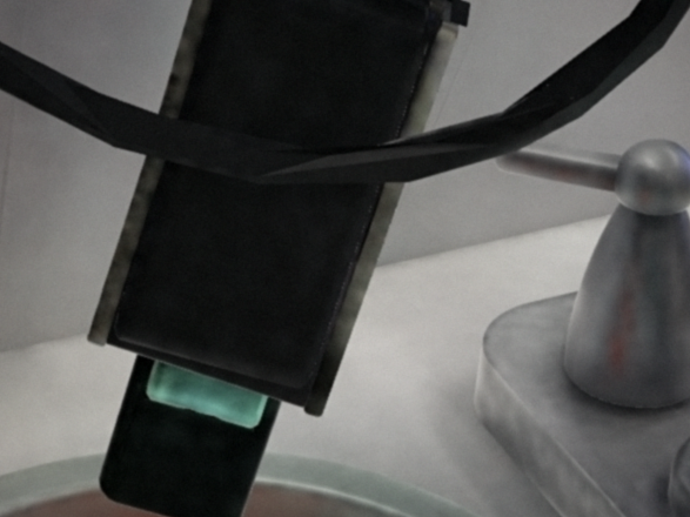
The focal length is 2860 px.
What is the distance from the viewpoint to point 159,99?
598 mm

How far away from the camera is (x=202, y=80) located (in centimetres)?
36.0

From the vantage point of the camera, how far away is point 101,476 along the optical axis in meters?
0.42

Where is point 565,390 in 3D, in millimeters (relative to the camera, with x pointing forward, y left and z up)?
(584, -45, -27)

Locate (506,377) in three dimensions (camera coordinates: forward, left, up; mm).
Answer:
(587, -33, -24)

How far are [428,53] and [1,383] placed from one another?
0.873ft

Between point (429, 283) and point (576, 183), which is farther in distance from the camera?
point (429, 283)

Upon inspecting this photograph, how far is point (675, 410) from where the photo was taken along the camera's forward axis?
1.903ft

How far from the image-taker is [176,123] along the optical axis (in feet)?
1.02

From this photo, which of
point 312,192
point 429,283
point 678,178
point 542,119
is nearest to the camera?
point 542,119

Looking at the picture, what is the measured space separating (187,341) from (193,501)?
56mm

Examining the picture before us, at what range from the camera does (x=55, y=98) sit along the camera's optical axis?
312mm

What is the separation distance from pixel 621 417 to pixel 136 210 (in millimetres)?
226

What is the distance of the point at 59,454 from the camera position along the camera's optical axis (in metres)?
0.58

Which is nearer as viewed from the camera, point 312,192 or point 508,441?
point 312,192

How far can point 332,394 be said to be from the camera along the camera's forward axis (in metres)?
0.61

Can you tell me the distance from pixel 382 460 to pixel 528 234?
9.4 centimetres
